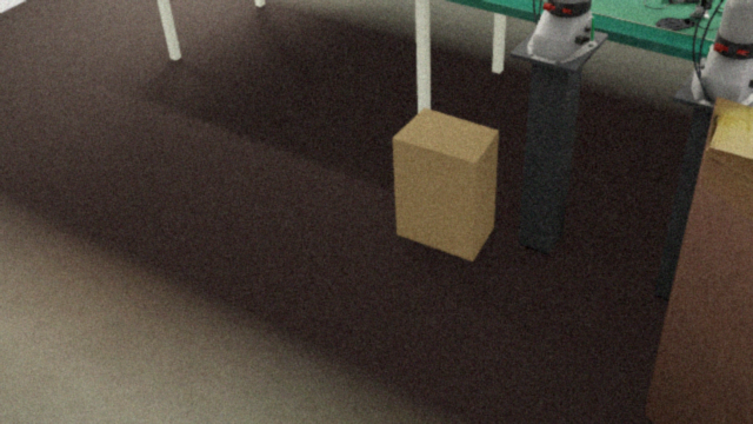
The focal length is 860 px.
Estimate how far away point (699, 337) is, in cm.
200.7
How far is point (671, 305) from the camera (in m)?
2.064
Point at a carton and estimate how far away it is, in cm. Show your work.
Location: (435, 180)
Edge pixels: (440, 249), (447, 115)
Size in pixels = sqrt((447 - 440)**2 + (249 - 115)**2) = 134 px
Physical size ~ 44.6 cm
Depth = focal length * physical size / size in pixels = 860 * 44.6 / 134 = 286.2 cm
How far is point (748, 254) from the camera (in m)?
1.770
